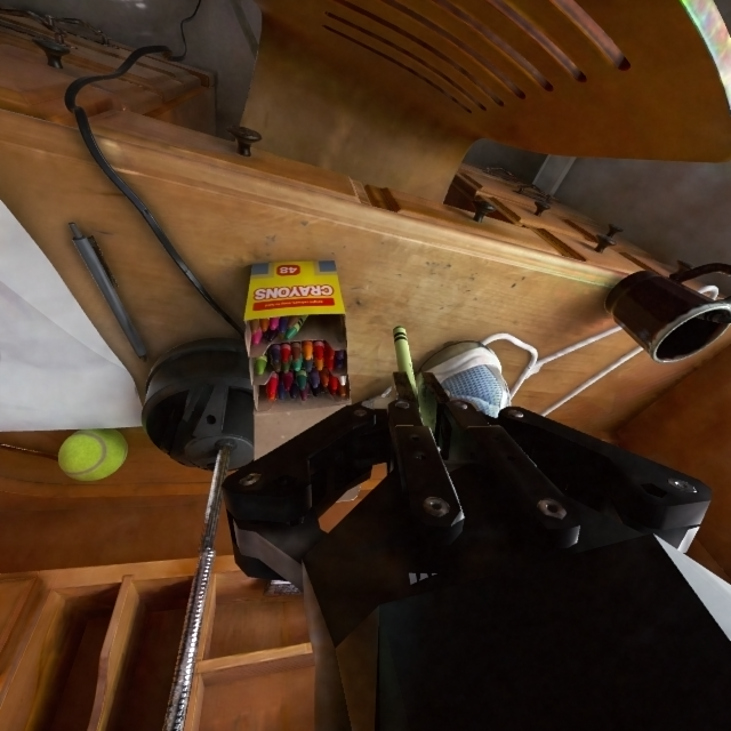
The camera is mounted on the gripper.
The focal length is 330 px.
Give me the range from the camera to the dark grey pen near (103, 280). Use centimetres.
Depth: 27.2 cm.

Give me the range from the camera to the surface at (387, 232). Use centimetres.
Depth: 29.5 cm.

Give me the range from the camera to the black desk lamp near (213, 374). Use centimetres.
Depth: 30.9 cm.

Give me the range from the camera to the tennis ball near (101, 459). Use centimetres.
Depth: 36.6 cm.

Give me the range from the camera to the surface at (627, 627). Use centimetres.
Depth: 3.5 cm.

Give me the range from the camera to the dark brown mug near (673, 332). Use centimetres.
Depth: 36.9 cm.

